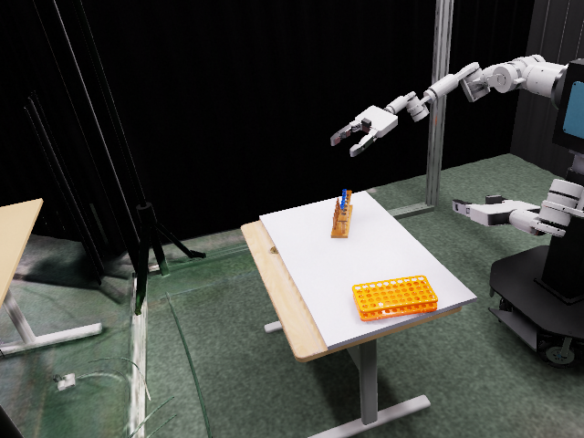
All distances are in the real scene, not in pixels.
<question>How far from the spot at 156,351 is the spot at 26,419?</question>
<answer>0.57m</answer>
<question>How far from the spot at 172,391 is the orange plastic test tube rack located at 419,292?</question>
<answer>1.17m</answer>
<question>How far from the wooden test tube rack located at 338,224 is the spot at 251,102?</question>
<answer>1.19m</answer>
